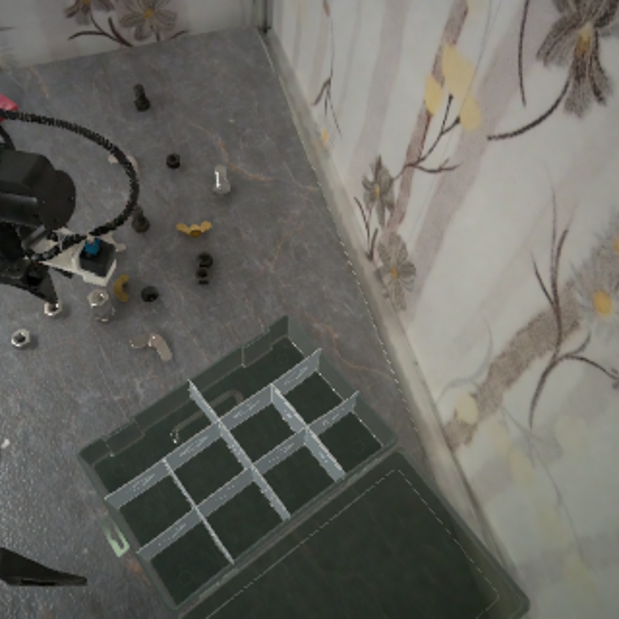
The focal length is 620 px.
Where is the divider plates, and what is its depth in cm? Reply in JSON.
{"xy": [122, 496], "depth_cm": 67.3}
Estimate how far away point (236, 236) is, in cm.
88.2
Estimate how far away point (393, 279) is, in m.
0.822
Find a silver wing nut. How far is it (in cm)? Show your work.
Pixel: (155, 341)
Opposite edges: (136, 336), (172, 353)
Size in the image = sqrt((172 - 136)**2 + (353 - 336)**2) = 40 px
Real size ~ 5.0 cm
Depth = focal length * real size / size in the image = 620 * 5.0 / 40 = 77.5 cm
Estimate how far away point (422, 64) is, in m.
0.639
